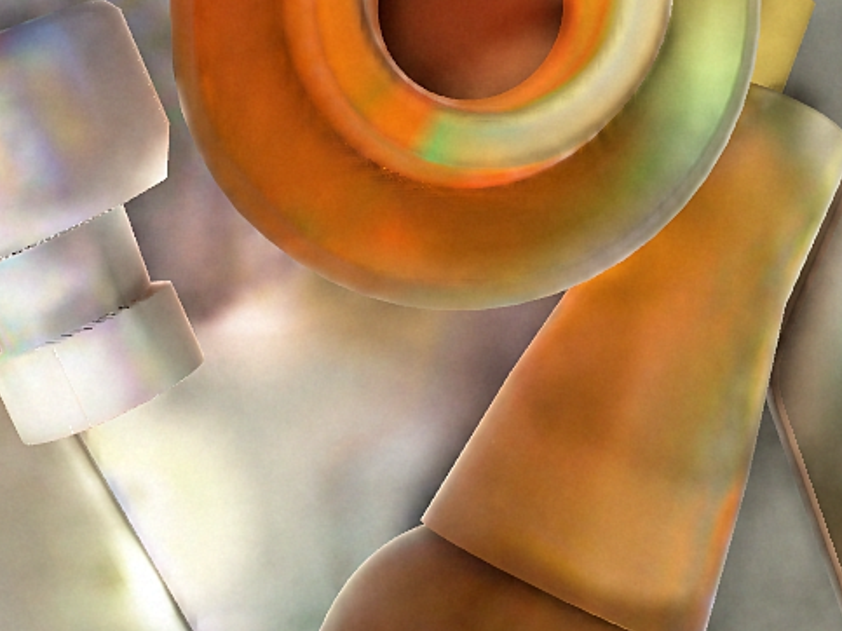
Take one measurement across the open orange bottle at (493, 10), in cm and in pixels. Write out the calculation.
Real size: about 3.9 cm
Opposite edges: (169, 10), (760, 10)
Size in pixels = 760 - 169 = 591 px
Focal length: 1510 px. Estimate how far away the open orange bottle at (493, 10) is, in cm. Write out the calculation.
Depth = focal length * real size / size in pixels = 1510 * 3.9 / 591 = 10.0 cm
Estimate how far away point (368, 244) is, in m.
0.10
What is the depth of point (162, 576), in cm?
18.8
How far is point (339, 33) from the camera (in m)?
0.09
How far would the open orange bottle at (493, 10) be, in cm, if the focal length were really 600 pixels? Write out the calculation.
Depth = focal length * real size / size in pixels = 600 * 3.9 / 591 = 4.0 cm
